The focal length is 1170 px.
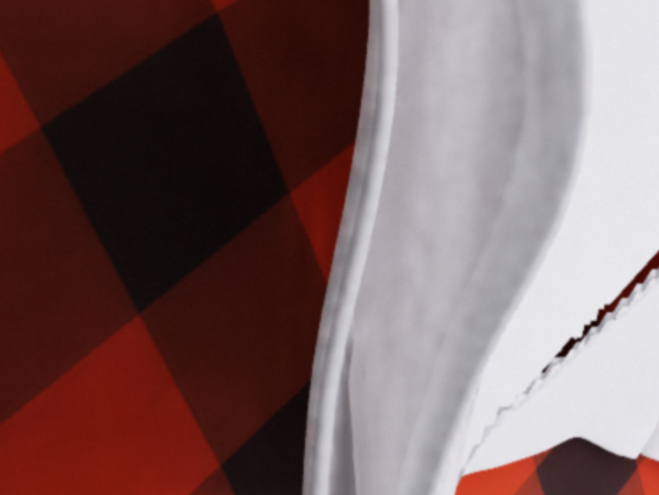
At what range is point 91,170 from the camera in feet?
0.685

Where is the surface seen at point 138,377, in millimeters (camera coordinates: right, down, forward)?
(-36, 24, 225)

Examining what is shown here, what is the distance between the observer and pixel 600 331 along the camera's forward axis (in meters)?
0.287

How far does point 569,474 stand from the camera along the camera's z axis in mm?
335

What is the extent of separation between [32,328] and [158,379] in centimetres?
3.0

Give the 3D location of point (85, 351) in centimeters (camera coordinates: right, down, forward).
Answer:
(-4.3, 1.9, 21.5)

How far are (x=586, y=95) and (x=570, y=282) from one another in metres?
0.175

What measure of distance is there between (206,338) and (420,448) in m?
0.118

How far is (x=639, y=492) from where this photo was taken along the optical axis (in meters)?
0.367

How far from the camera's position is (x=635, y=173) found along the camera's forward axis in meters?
0.279

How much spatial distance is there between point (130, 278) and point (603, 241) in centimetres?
12.0

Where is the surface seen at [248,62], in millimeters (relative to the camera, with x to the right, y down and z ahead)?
(-15, -35, 227)

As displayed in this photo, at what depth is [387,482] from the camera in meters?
0.131

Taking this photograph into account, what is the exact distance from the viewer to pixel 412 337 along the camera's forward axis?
0.129 meters

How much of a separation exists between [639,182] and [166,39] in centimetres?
12.6

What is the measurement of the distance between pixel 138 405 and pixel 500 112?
0.127 metres

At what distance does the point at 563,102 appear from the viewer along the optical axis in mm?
110

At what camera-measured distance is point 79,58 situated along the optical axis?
203 mm
